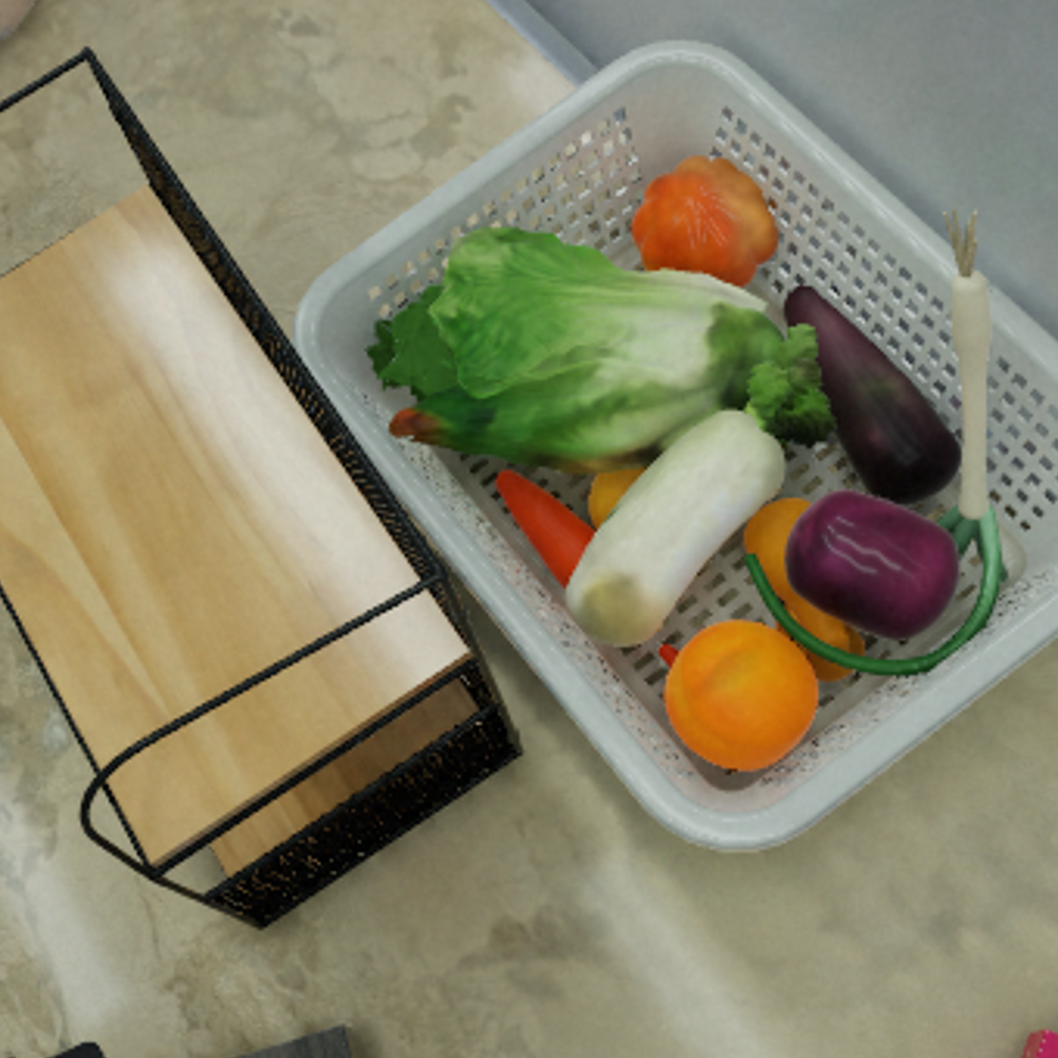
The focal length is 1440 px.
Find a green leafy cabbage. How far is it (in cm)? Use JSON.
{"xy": [630, 374], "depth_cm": 67.8}
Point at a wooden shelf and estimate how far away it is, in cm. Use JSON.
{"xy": [278, 723], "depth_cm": 57.5}
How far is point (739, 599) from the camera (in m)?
0.727
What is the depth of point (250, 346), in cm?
64.1
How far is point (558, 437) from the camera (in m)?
0.676
